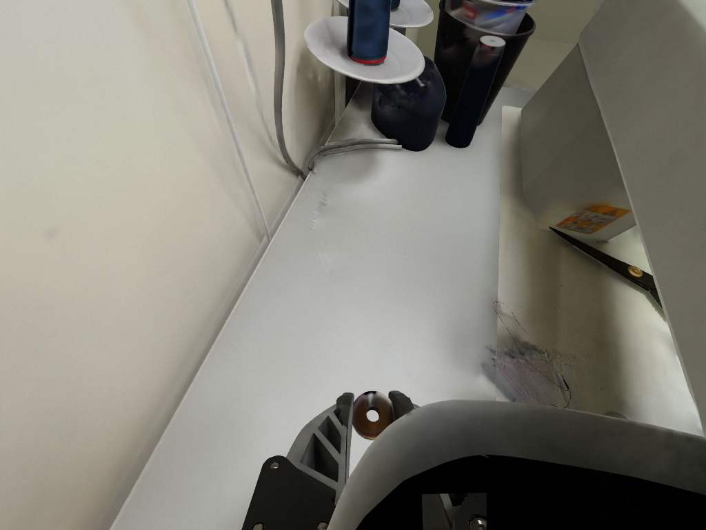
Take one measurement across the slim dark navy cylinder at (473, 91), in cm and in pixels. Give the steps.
Actual size ≈ 3.5 cm
Edge pixels: (462, 87), (487, 96)
Apparent size = √((487 − 462)² + (96 − 87)²) = 27 px
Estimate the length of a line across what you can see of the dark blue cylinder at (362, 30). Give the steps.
Actual size ≈ 4.2 cm
Edge pixels: (347, 30), (388, 32)
Apparent size = √((388 − 347)² + (32 − 30)²) = 41 px
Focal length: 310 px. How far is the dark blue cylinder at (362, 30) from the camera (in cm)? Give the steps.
Depth = focal length × actual size / apparent size = 310 × 4.2 / 41 = 31.8 cm
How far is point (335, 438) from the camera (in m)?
0.12
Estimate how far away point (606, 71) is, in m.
0.29
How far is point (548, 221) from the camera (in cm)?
36.6
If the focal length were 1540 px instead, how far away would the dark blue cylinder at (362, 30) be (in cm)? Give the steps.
Depth = focal length × actual size / apparent size = 1540 × 4.2 / 41 = 157.8 cm
